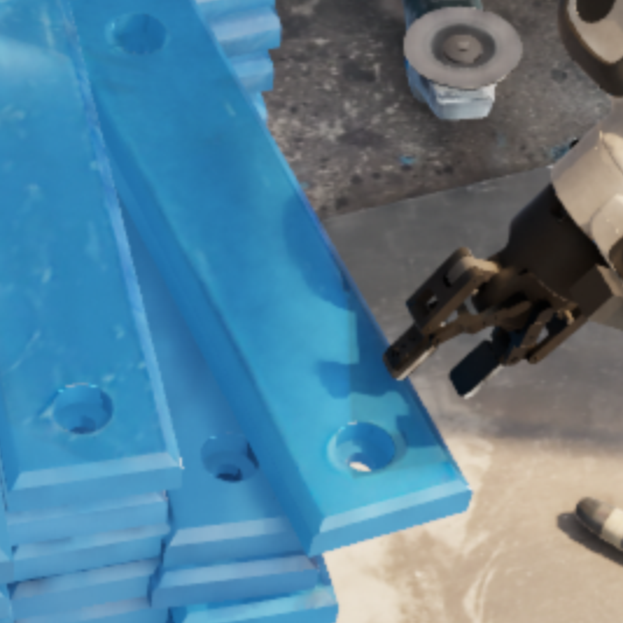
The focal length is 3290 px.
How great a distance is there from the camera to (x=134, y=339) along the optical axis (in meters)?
2.138

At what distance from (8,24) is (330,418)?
1.255ft

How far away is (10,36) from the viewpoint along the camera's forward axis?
2300 millimetres

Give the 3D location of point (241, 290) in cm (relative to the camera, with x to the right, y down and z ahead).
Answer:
(-4.7, -1.4, 221.9)

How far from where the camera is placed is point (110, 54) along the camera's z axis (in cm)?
234.1

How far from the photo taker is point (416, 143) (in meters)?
2.717

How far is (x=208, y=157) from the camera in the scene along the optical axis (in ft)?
7.518

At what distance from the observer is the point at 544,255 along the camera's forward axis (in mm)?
2110

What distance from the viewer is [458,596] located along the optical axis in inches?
95.23

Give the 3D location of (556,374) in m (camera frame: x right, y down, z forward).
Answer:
(0.189, 0.048, 2.549)

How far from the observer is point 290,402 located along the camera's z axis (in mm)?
2164

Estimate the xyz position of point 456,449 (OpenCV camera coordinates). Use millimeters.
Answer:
(109, 104, 2500)

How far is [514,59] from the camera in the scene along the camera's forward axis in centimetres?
264.9
